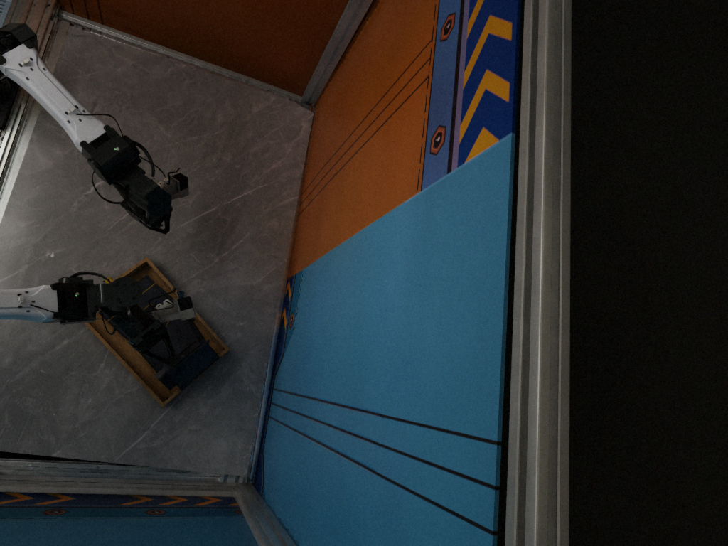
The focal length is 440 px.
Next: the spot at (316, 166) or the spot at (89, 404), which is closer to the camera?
the spot at (89, 404)

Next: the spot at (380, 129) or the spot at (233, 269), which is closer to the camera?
the spot at (380, 129)

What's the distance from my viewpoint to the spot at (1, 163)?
1.088 m

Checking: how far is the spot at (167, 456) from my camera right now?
1.110 m

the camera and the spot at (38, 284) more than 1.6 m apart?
no

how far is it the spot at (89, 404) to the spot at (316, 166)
0.842 m

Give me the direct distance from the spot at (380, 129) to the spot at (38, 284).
0.898 m

